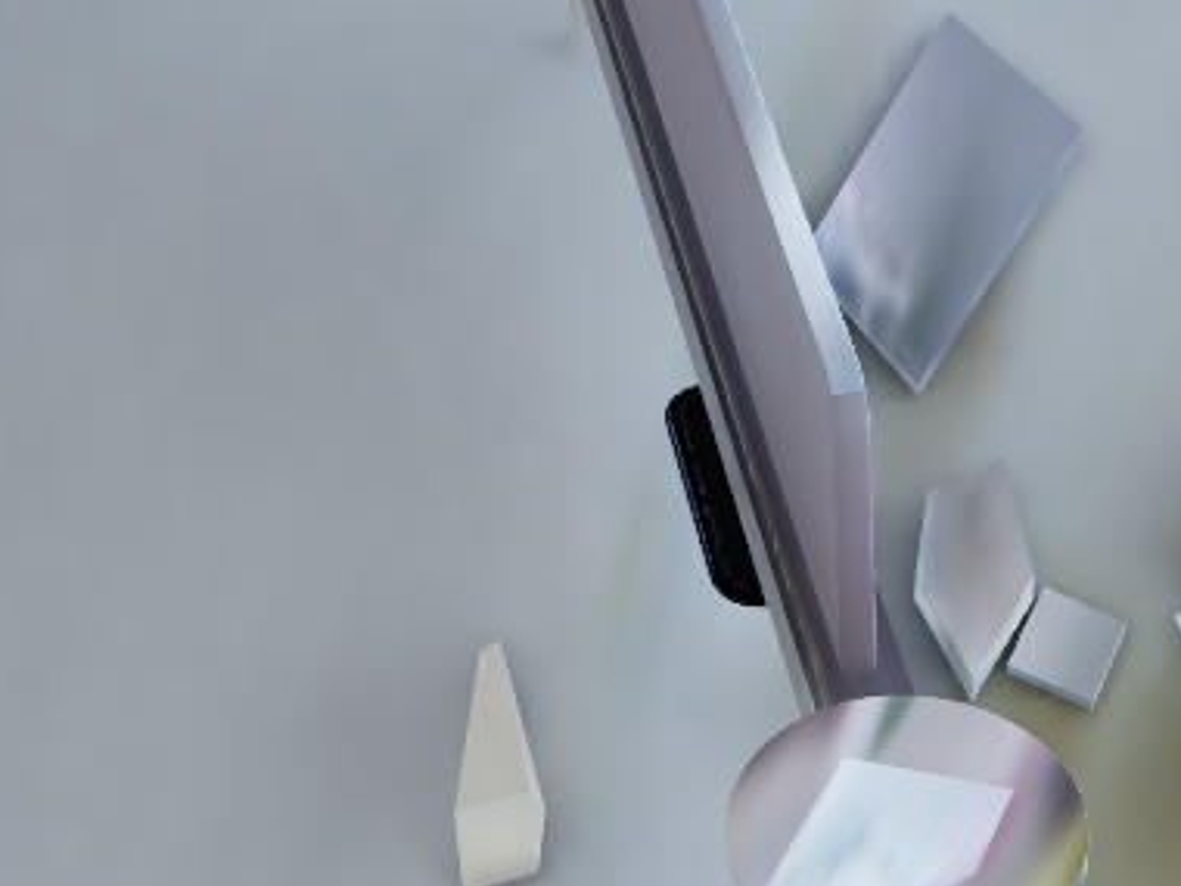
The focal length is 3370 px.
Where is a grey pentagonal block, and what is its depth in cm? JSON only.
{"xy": [965, 564], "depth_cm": 206.4}
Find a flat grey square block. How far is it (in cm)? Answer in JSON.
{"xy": [1064, 635], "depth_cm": 203.5}
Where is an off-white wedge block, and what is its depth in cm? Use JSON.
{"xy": [501, 853], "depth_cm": 191.8}
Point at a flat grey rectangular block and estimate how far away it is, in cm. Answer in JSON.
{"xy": [965, 209], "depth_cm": 232.8}
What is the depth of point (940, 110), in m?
2.413
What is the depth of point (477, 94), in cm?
249.3
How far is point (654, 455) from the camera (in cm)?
219.1
